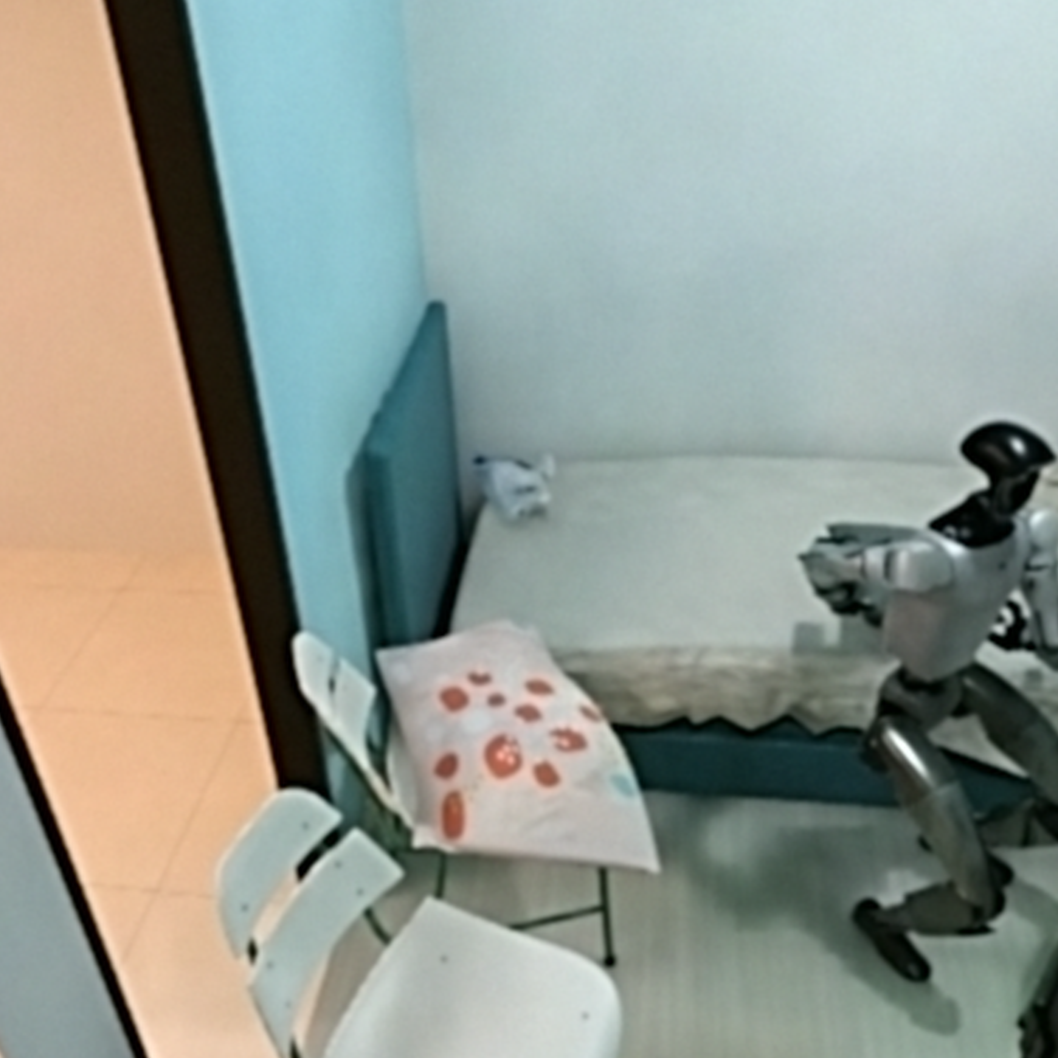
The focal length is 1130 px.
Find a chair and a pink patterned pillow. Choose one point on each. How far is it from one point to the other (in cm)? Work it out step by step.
Chair: at (353, 735), depth ≈ 213.0 cm
Pink patterned pillow: at (575, 800), depth ≈ 202.0 cm
Difference in the image plane ≈ 41.9 cm
Depth difference = 213.0 - 202.0 = 11.0 cm
Total distance = √(difference in the image plane² + depth difference²) = √(41.9² + 11.0²) = 43.3 cm
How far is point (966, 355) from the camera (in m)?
2.957
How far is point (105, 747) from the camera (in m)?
3.053
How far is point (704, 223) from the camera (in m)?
2.885
